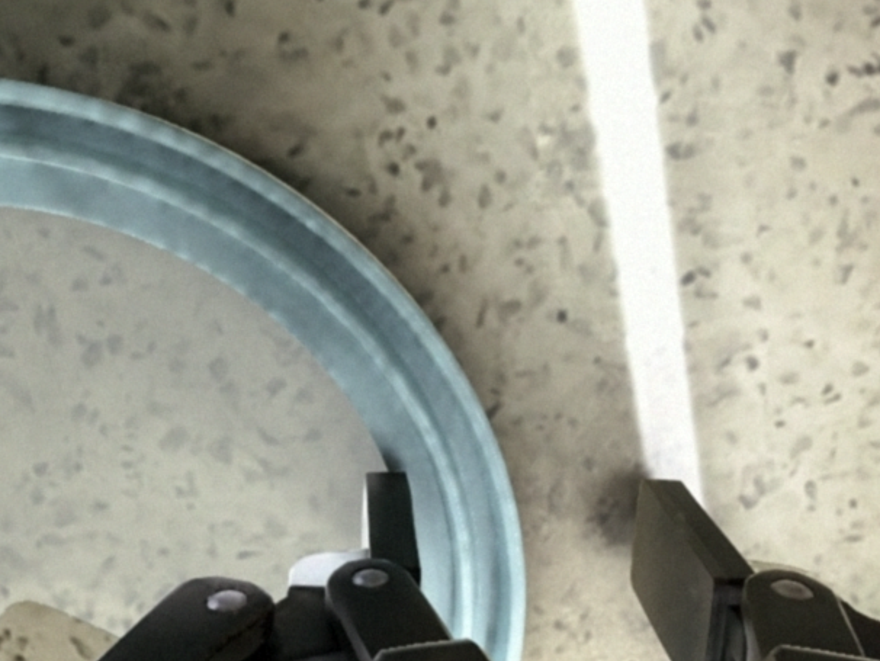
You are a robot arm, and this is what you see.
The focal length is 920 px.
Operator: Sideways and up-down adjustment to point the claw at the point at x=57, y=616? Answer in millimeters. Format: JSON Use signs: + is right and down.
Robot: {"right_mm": -88, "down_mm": 22}
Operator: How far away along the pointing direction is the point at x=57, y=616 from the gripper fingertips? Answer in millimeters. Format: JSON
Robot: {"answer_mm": 5}
